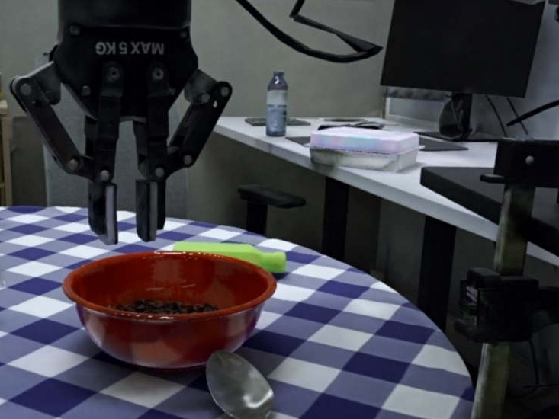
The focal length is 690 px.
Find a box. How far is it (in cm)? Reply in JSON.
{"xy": [399, 151], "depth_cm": 140.2}
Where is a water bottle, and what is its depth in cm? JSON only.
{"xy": [272, 120], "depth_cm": 192.7}
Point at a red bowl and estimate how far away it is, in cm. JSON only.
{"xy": [245, 292], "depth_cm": 57.9}
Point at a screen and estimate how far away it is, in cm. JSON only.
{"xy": [477, 42], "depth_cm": 190.2}
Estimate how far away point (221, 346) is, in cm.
49.2
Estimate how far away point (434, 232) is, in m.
2.008
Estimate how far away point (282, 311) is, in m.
0.635
